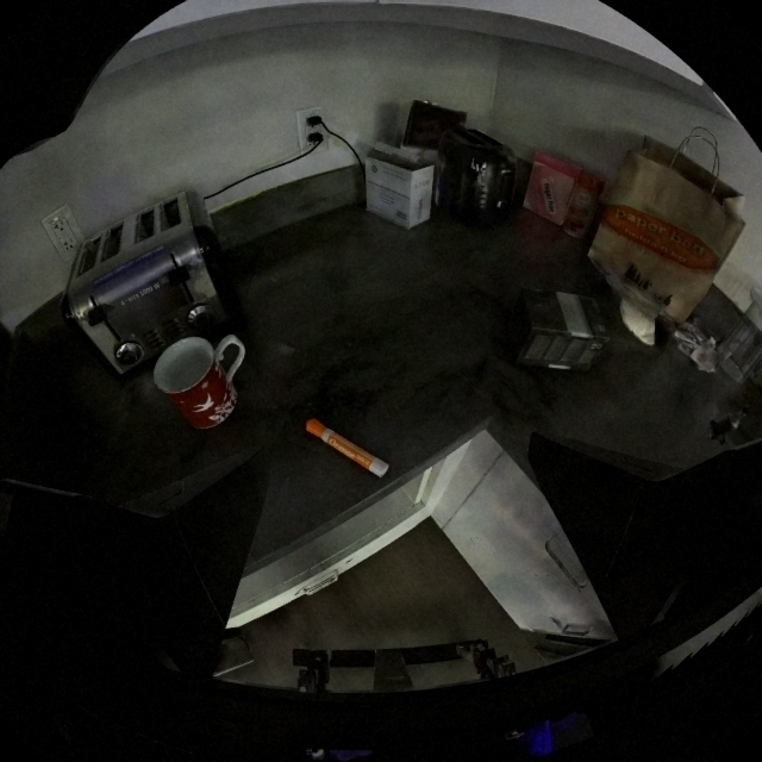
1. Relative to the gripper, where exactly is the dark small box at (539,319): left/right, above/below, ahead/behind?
That's 8.9 in to the right, 0.5 in up and 13.6 in forward.
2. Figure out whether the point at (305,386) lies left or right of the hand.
I'm going with left.
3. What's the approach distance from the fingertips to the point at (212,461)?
Looks like 11.3 in.
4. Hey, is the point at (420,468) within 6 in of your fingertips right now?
no
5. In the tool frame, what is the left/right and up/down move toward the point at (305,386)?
To center the point at (305,386) on the tool axis, the gripper moves 3.9 in to the left and 3.5 in down.
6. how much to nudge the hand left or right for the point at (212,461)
It comes to 8.7 in to the left.
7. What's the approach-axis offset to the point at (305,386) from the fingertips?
Close to 14.8 in.
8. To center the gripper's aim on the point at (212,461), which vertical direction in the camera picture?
The answer is down.
